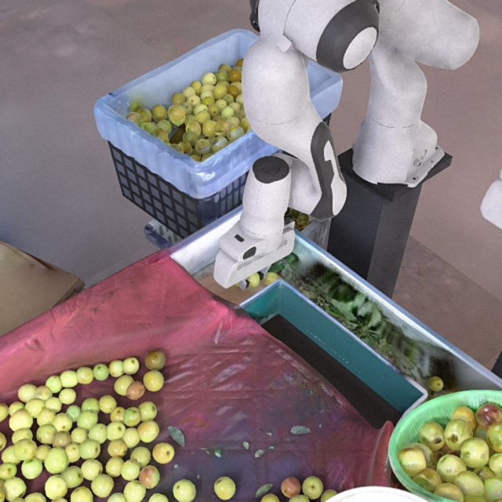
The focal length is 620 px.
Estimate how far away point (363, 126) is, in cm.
136.4
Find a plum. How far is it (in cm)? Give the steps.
Pixel: (105, 487)
Endpoints: (92, 480), (111, 490)
Size in the image = sqrt((111 - 92)**2 + (490 - 480)**2) = 21 px
Actual size ~ 3.5 cm
Depth = focal length * actual size / size in the image = 620 * 3.5 / 21 = 103.3 cm
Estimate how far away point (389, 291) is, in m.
1.700
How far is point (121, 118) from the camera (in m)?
1.486
